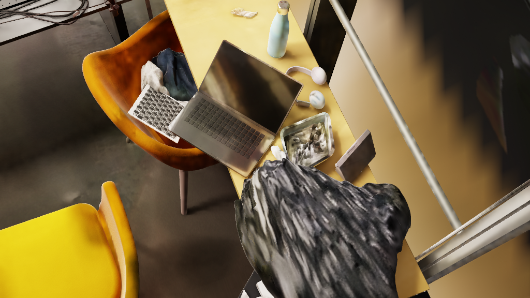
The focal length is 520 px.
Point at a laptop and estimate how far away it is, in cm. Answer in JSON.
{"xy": [237, 117], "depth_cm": 180.9}
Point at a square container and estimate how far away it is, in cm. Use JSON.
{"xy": [313, 143], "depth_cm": 176.0}
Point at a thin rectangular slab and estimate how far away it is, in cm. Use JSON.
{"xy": [355, 154], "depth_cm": 172.0}
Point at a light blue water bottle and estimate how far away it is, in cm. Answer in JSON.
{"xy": [277, 26], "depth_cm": 178.8}
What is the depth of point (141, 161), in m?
2.509
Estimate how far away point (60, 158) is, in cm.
248.5
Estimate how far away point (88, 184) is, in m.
2.439
